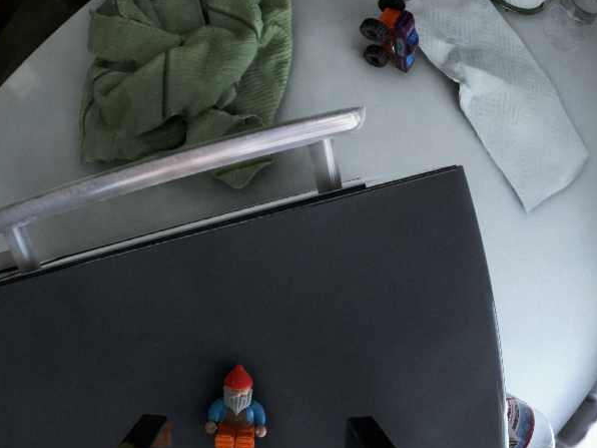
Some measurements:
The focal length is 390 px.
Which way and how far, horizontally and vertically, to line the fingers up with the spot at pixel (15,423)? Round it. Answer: Getting the TCP in line with the spot at pixel (15,423) takes 13cm left and 4cm down.
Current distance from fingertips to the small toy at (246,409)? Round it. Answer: The small toy at (246,409) sits 5cm from the gripper's fingertips.
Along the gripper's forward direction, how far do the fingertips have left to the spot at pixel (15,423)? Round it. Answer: The along-axis distance from the fingertips to the spot at pixel (15,423) works out to 6cm.
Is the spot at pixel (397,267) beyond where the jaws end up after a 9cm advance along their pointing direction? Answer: No
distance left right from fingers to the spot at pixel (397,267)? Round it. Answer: The sideways correction needed to align the end effector with the spot at pixel (397,267) is 6cm right.
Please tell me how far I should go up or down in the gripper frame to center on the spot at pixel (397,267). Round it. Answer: In tool coordinates, the vertical delta from the gripper's pointing axis to the spot at pixel (397,267) is 5cm up.
